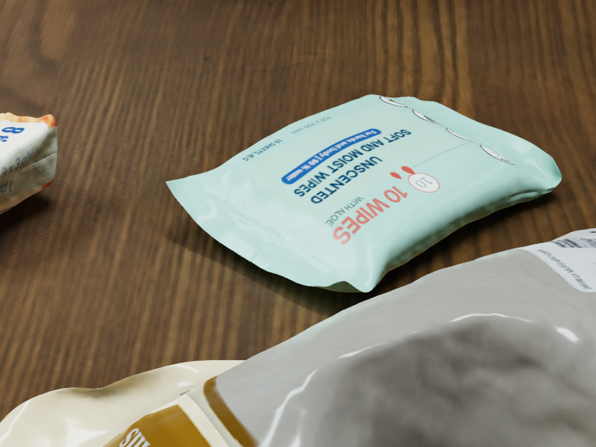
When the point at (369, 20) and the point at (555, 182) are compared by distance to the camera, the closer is the point at (555, 182).
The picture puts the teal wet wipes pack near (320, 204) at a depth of sixty-three centimetres.
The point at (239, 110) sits seventy-four centimetres from the camera.
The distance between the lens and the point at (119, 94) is seventy-five centimetres.
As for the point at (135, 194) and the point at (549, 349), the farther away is the point at (135, 194).
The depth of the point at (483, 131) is seventy centimetres.
